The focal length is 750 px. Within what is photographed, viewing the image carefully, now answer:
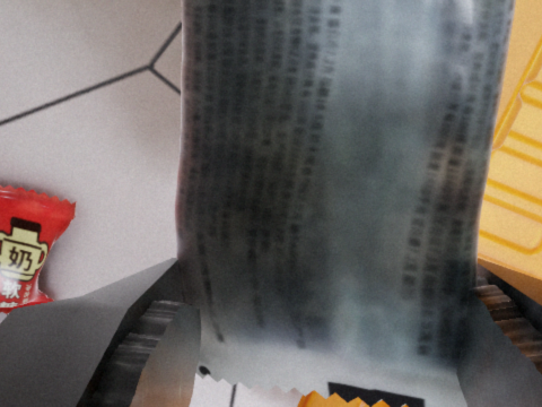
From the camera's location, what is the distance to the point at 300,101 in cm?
8.5

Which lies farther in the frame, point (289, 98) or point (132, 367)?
point (289, 98)

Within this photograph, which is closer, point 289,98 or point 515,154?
point 289,98

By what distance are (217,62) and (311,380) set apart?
1.88 inches

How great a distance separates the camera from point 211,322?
4.20 inches

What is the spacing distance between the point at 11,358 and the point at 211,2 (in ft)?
0.144

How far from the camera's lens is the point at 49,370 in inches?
2.42

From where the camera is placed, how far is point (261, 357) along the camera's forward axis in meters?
0.109

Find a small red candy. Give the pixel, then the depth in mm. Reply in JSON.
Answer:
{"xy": [11, 266], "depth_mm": 203}

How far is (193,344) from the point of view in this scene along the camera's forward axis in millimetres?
97

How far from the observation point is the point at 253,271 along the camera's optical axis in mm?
97

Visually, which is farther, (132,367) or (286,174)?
(286,174)

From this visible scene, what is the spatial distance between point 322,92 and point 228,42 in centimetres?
1.2

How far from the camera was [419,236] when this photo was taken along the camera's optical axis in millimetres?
87

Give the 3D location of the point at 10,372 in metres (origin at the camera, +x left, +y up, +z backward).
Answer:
(0.021, -0.013, -0.061)

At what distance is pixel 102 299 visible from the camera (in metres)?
0.078

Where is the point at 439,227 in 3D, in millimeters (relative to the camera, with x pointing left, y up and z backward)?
(-19, -3, -86)

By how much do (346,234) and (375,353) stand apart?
0.020 meters
